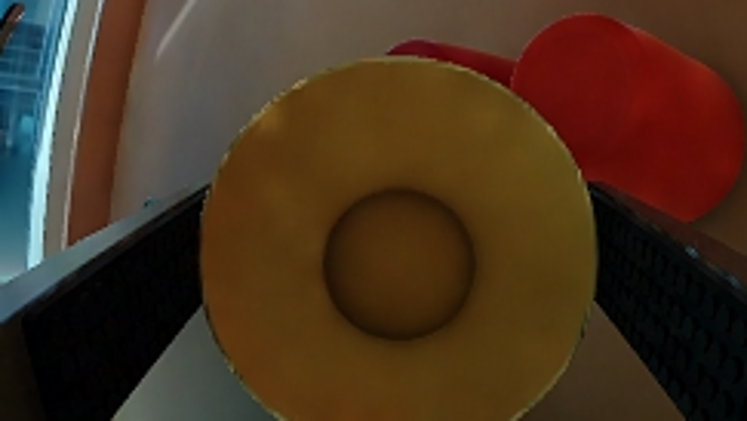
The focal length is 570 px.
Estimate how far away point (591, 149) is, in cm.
16.5
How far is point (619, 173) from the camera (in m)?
0.173
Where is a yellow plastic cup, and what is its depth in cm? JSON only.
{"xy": [327, 219], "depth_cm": 18.0}
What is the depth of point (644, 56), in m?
0.154
